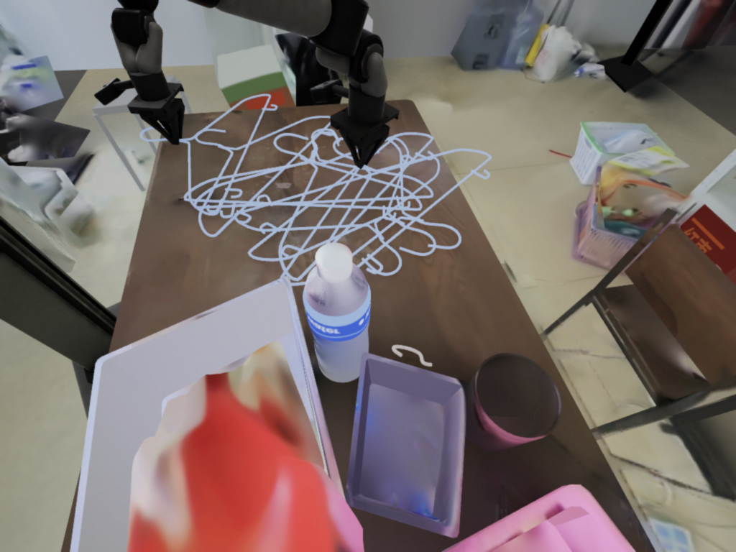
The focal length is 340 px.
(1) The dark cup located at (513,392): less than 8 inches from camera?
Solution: nope
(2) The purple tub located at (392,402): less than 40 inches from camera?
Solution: yep
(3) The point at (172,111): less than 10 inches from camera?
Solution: nope
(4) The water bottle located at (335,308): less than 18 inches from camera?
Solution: yep
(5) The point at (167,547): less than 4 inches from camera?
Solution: nope
